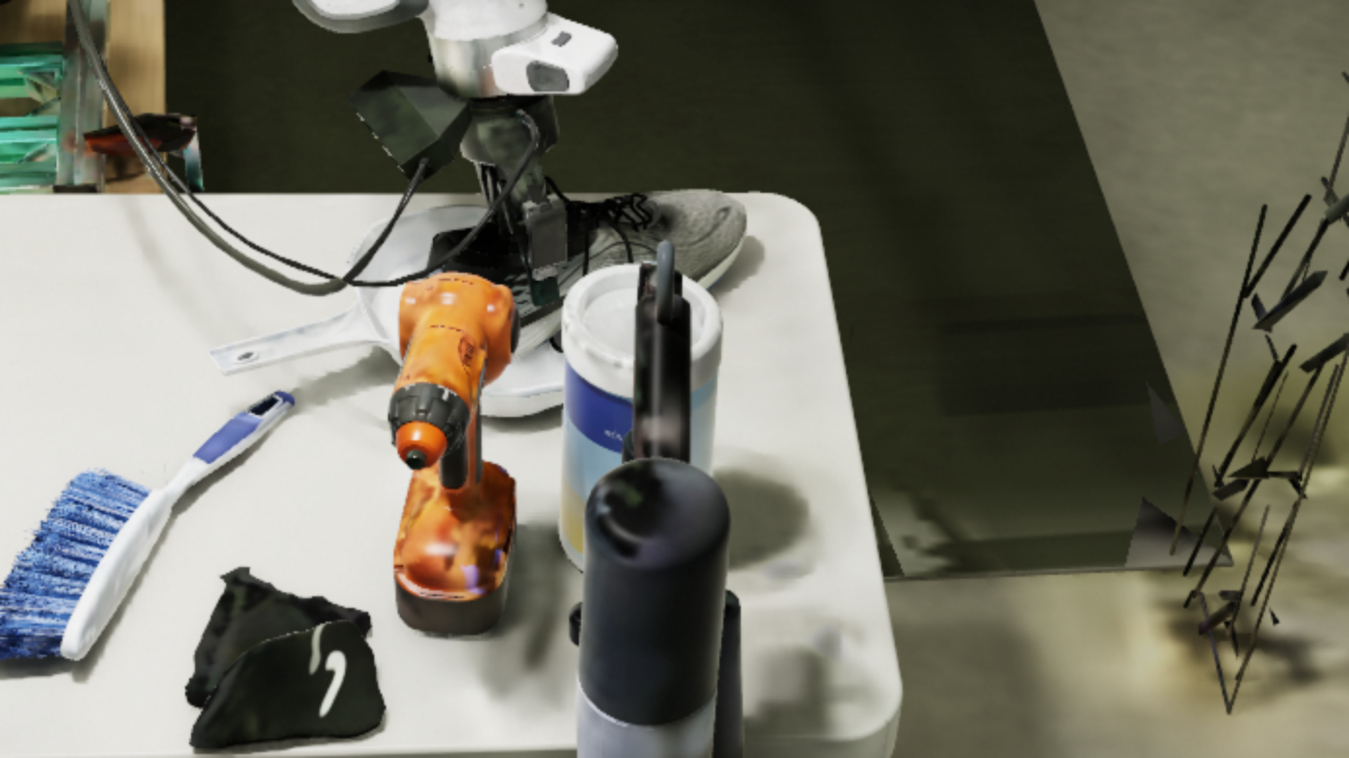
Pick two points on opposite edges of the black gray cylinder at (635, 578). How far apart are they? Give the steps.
Physical size ≈ 8.0 cm
Opposite edges: (583, 579), (726, 577)
Size in pixels = √((726 - 583)² + (579 - 577)²) = 143 px
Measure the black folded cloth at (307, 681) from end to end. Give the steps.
Physical size ≈ 10.7 cm
Opposite edges: (214, 689), (377, 676)
Size in pixels = √((377 - 214)² + (689 - 676)²) = 164 px
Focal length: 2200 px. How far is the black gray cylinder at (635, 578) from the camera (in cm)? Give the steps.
Depth = focal length × physical size / size in pixels = 2200 × 8.0 / 143 = 123.1 cm
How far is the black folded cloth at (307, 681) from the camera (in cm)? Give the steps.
Depth = focal length × physical size / size in pixels = 2200 × 10.7 / 164 = 143.5 cm
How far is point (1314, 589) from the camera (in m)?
2.798
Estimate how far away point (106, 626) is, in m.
1.516
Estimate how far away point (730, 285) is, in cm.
182.7
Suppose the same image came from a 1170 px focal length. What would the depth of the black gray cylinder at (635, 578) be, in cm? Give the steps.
Depth = focal length × physical size / size in pixels = 1170 × 8.0 / 143 = 65.5 cm
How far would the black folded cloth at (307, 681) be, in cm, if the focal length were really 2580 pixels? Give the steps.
Depth = focal length × physical size / size in pixels = 2580 × 10.7 / 164 = 168.3 cm
